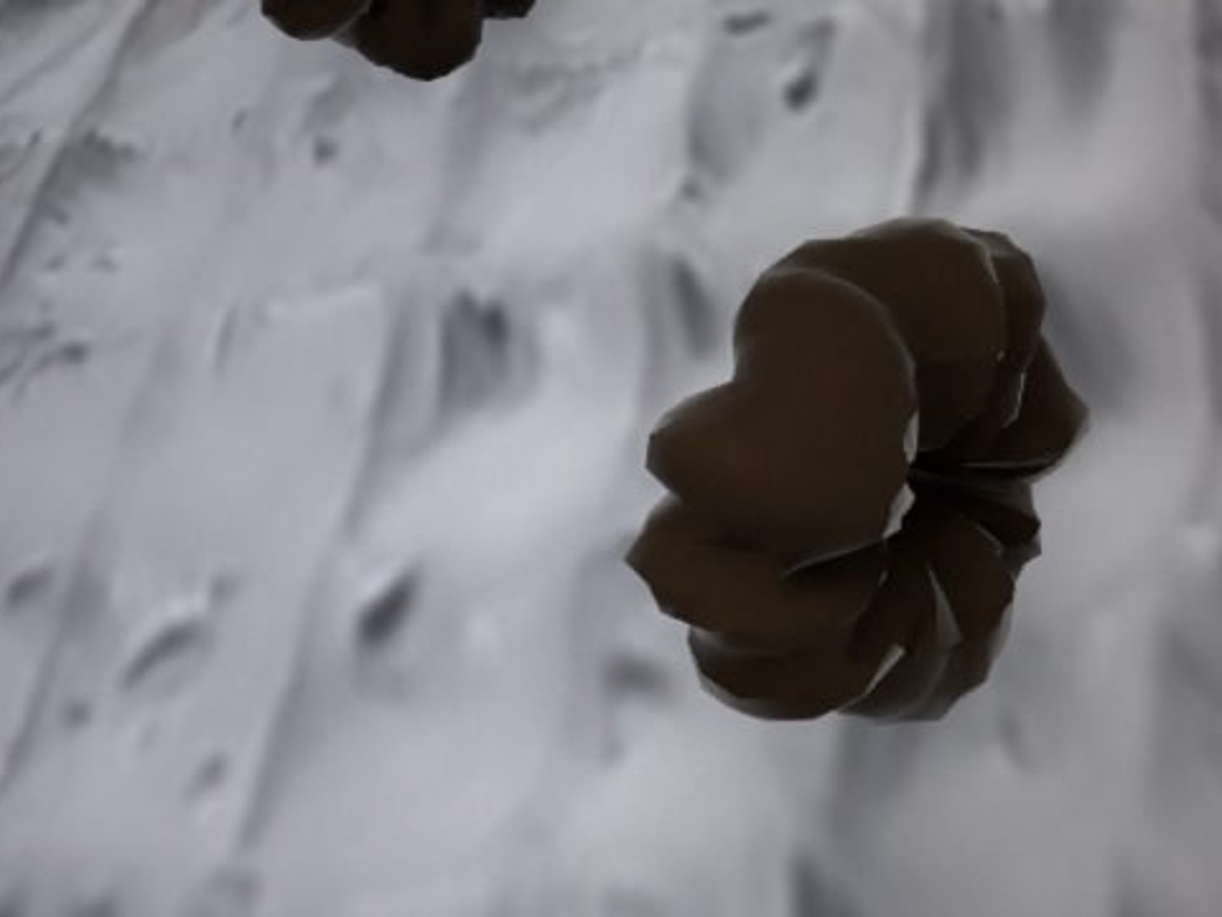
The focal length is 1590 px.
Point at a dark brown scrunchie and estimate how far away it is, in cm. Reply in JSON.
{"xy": [846, 520], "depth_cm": 12.3}
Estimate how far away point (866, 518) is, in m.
0.124
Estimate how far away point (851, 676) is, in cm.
13.0
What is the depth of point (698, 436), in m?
0.126
